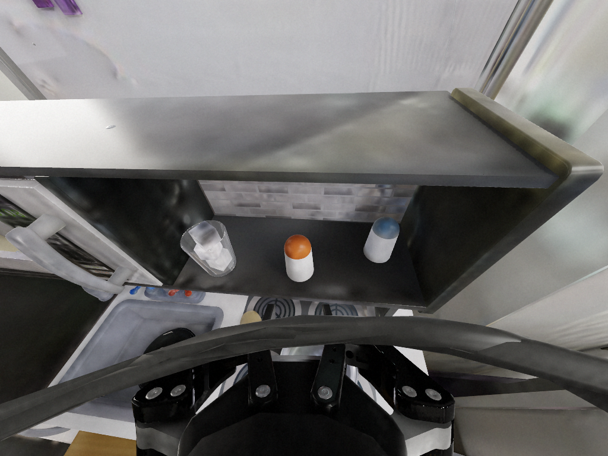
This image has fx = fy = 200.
What's the distance from my viewpoint to the microwave door located at [63, 249]?
Answer:
19.8 cm
Please tell me the depth of the spot at pixel [377, 362] as seen from the camera.
Answer:
13.0 cm
Report the depth value at the spot at pixel [126, 344].
Answer:
45.0 cm
Estimate the camera's range to the cube located at [206, 234].
Answer:
20.6 cm
